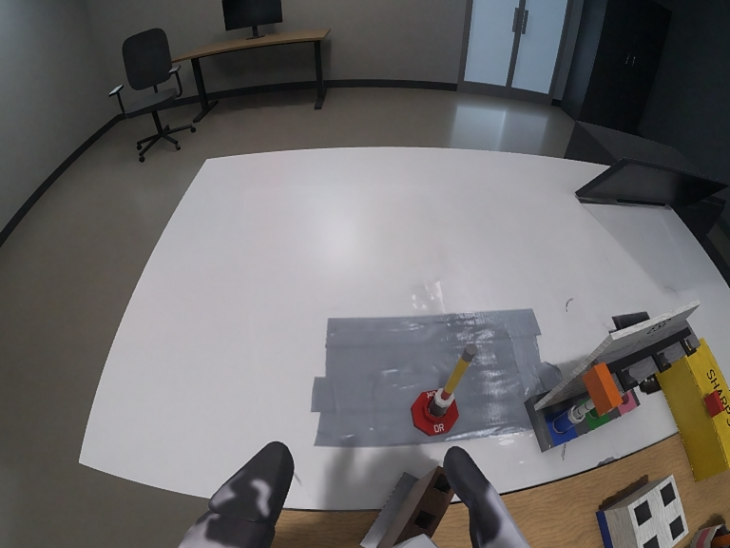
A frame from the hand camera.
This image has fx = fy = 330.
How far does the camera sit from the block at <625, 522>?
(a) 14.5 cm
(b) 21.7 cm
(b)
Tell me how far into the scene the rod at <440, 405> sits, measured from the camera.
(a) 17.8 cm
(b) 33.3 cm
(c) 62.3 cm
(b)
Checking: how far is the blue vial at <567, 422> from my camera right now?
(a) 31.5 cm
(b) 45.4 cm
(a)
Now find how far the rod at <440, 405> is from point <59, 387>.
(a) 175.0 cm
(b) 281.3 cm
(a)
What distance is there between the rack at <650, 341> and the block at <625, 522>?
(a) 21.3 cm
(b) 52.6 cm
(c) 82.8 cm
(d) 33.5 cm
(a)
